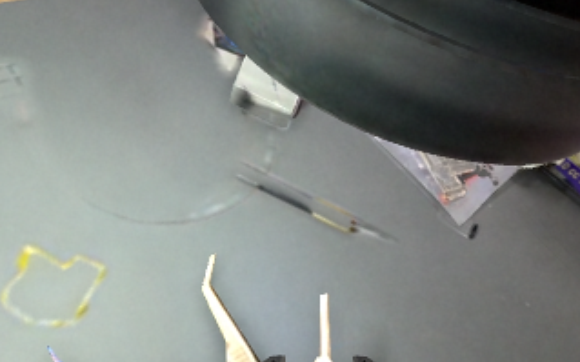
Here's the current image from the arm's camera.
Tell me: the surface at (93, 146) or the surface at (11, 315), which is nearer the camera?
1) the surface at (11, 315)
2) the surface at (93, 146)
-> 1)
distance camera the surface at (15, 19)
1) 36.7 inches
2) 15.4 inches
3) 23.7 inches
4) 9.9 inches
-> 4)
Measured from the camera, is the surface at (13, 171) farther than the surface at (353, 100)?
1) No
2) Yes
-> 2)
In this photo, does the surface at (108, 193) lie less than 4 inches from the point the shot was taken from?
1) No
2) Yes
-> 1)
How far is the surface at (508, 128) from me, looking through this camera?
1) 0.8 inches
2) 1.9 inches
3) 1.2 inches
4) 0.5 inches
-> 2)
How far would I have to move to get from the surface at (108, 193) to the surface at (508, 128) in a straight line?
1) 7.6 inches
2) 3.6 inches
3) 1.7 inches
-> 1)
